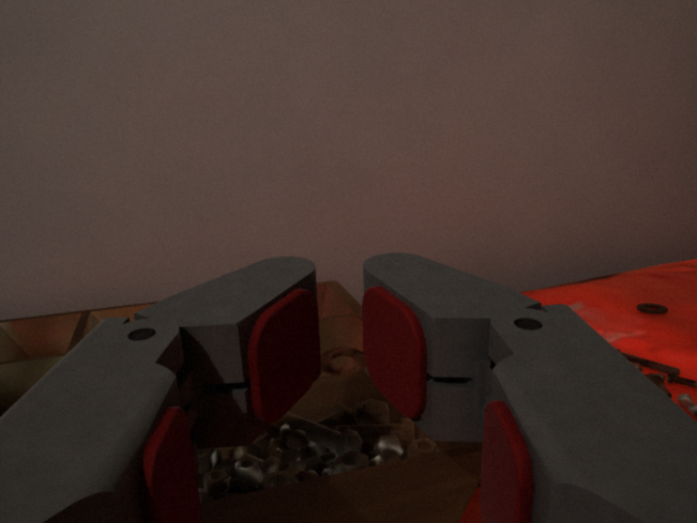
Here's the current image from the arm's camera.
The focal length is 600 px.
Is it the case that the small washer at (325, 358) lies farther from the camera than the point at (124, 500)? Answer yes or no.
yes

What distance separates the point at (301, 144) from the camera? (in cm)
Seen from the camera, the point at (301, 144) lies at a depth of 42 centimetres.

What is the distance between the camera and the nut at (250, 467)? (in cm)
The depth of the nut at (250, 467) is 19 centimetres.

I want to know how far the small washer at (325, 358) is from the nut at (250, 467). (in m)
The small washer at (325, 358) and the nut at (250, 467) are 0.04 metres apart.

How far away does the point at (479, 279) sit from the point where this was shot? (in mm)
From the viewpoint of this photo, the point at (479, 279) is 159 millimetres away.

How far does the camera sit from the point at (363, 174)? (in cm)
The range from the camera to the point at (363, 174) is 44 centimetres.

